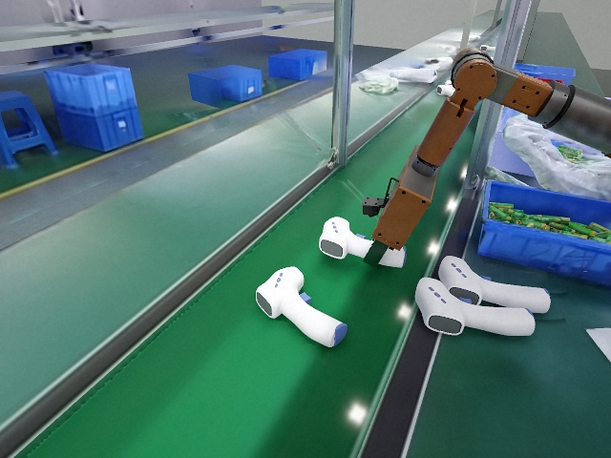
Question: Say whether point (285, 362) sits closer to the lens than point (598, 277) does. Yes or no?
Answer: Yes.

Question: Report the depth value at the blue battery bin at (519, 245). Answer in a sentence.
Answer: The depth of the blue battery bin at (519, 245) is 0.641 m.

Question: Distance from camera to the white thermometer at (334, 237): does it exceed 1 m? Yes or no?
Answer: No.

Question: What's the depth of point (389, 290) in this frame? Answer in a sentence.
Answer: The camera is separated from point (389, 290) by 0.623 m.

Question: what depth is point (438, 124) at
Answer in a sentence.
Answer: From where the picture was taken, point (438, 124) is about 0.486 m away.

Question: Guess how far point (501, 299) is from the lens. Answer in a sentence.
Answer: The distance between the lens and point (501, 299) is 0.557 m.

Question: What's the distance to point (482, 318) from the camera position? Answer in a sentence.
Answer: The distance between the camera and point (482, 318) comes out to 0.516 m.

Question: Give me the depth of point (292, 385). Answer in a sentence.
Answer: In this image, the depth of point (292, 385) is roughly 0.476 m.

